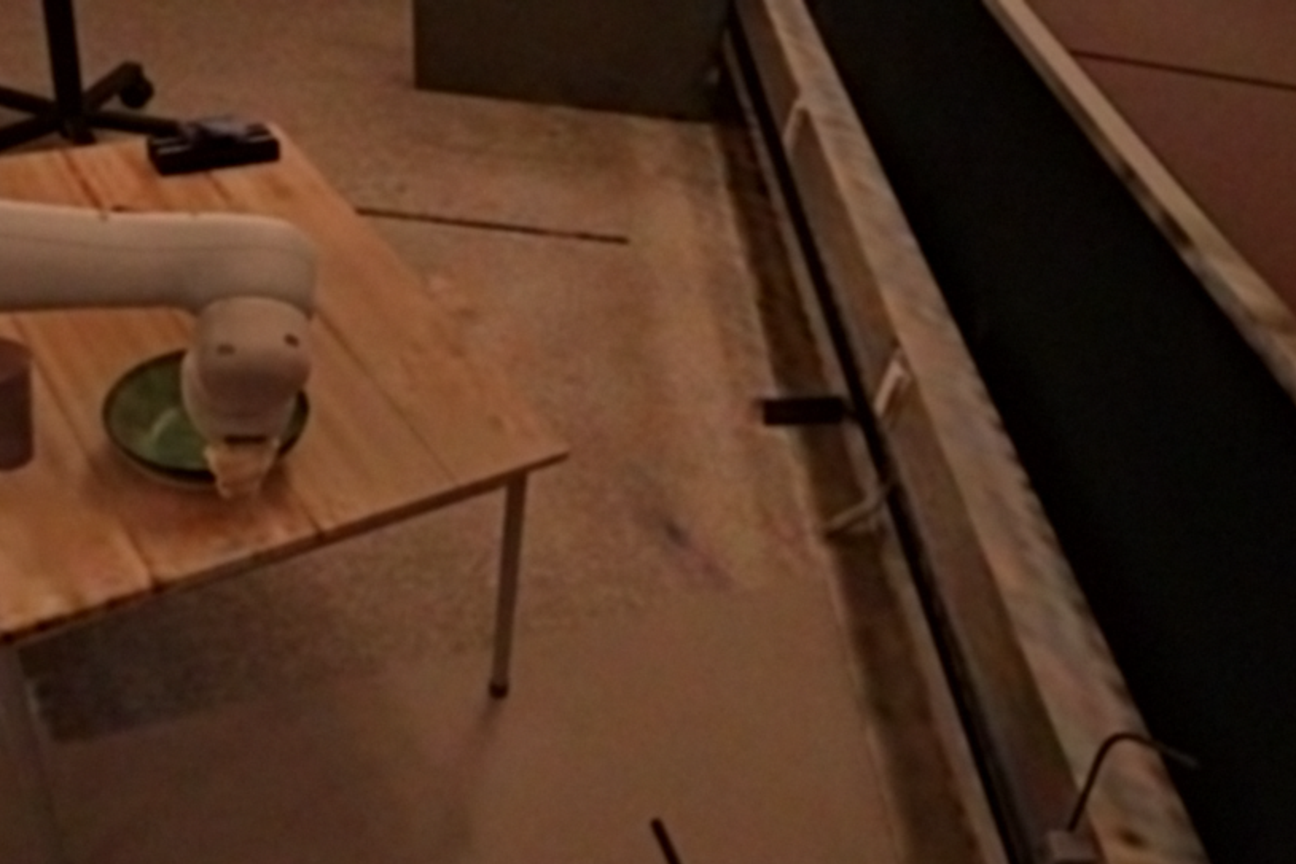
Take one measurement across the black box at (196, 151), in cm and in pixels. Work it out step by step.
Physical span ≈ 17.4 cm
Edge pixels: (148, 158), (279, 141)
Span in the image = √((279 - 148)² + (158 - 141)²) = 132 px
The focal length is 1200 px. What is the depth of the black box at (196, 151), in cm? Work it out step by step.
Depth = focal length · physical span / span in the image = 1200 · 17.4 / 132 = 158.2 cm
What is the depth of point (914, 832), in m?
1.553
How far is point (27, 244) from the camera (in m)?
0.744
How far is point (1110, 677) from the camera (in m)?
1.225
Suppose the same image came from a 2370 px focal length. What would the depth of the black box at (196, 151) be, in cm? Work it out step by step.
Depth = focal length · physical span / span in the image = 2370 · 17.4 / 132 = 312.4 cm
